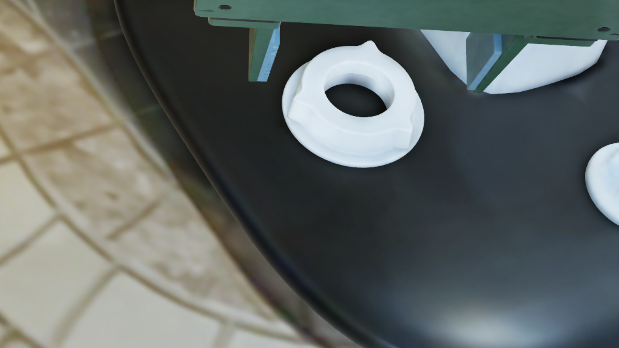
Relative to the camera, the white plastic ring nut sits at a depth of 70.4 centimetres.
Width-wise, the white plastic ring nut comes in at 6.1 centimetres.
